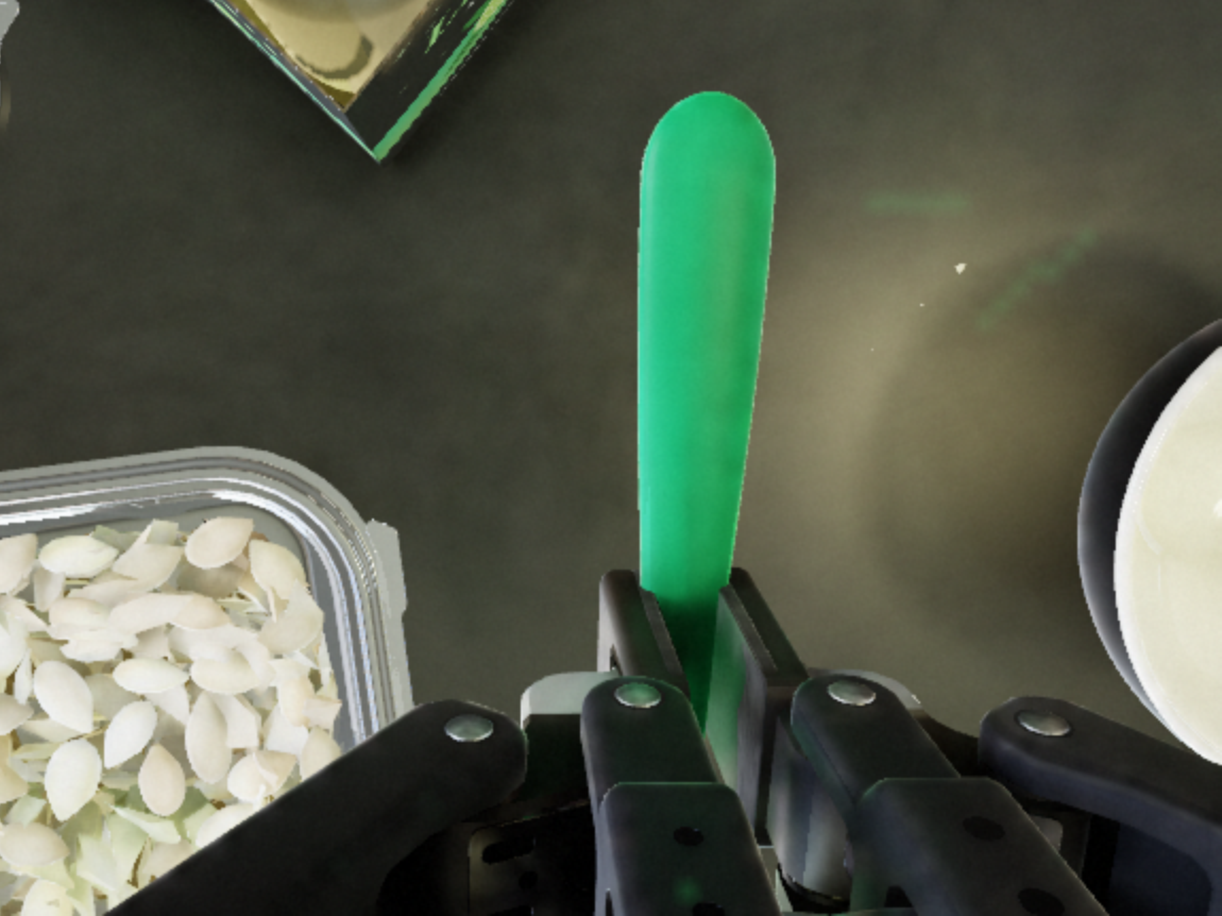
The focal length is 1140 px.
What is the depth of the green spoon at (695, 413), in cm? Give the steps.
Actual size ≈ 1.5 cm
Opposite edges: (637, 409), (752, 417)
Size in pixels = sqrt((752 - 637)^2 + (417 - 409)^2) = 115 px
Depth = focal length * actual size / size in pixels = 1140 * 1.5 / 115 = 14.9 cm
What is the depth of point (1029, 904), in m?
0.08
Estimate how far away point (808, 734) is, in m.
0.12
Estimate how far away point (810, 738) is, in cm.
11.7
